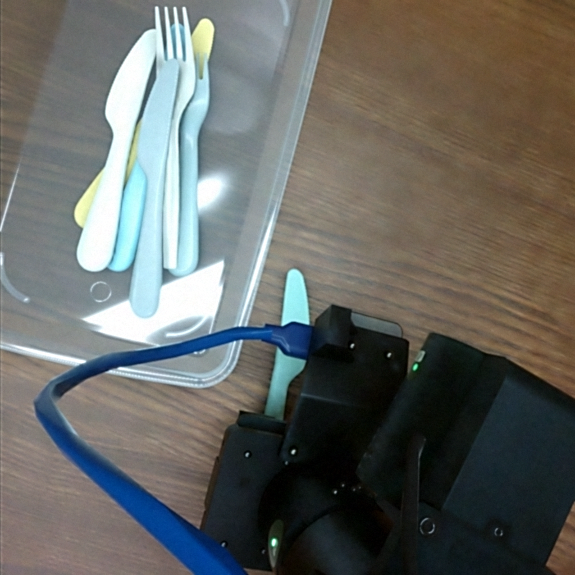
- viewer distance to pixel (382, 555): 16.2 cm
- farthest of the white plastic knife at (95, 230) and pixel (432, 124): pixel (432, 124)
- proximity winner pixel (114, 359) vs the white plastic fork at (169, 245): pixel (114, 359)
